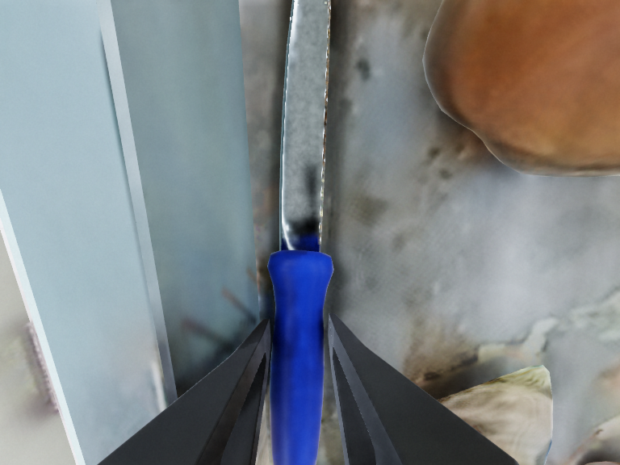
nearer of the blue handled knife at (293, 366) and point (234, 360):
Point (234, 360)
measured depth of point (190, 115):
0.066 m
camera range to point (306, 333):
0.101 m
point (406, 20) distance to camera:
0.087 m
